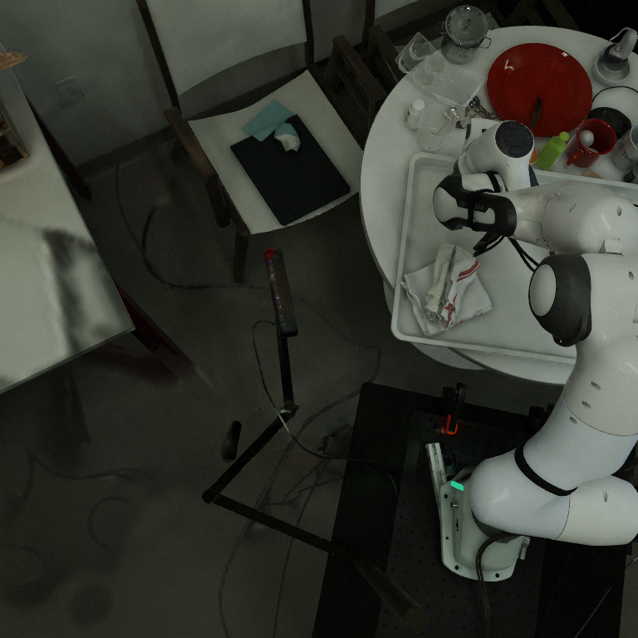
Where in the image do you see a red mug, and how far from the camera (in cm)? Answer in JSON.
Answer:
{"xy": [581, 160], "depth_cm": 154.5}

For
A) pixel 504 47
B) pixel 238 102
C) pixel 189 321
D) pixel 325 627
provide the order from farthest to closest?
pixel 238 102, pixel 189 321, pixel 504 47, pixel 325 627

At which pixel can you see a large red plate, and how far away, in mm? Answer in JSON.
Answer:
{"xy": [510, 94], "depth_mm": 1611}

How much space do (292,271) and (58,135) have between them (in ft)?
2.77

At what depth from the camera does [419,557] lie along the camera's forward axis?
4.322 ft

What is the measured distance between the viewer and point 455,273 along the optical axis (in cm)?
138.1

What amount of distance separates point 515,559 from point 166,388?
1241 mm

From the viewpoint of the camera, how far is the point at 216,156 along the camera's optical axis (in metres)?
1.92

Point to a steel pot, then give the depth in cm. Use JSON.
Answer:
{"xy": [457, 58], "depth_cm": 160.5}

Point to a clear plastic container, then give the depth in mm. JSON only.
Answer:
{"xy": [457, 89], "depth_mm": 1599}

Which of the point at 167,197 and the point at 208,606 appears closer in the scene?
the point at 208,606

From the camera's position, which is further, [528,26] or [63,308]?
[528,26]

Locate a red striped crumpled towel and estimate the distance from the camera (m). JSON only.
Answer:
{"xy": [439, 306], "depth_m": 1.409}

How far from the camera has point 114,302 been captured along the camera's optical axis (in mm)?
1444

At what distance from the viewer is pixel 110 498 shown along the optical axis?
2041 mm

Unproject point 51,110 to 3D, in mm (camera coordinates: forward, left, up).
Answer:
(1915, 776, 603)

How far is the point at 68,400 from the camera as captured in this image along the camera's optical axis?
210.7 centimetres

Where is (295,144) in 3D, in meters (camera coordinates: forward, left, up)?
(1.887, 0.068, 0.497)

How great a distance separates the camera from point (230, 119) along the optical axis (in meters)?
1.98

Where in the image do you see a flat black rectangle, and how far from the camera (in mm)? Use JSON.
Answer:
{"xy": [283, 182], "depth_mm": 1872}

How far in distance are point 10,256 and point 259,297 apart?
902mm

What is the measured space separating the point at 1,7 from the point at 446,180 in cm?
111.8

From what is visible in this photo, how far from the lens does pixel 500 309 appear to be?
1476 millimetres
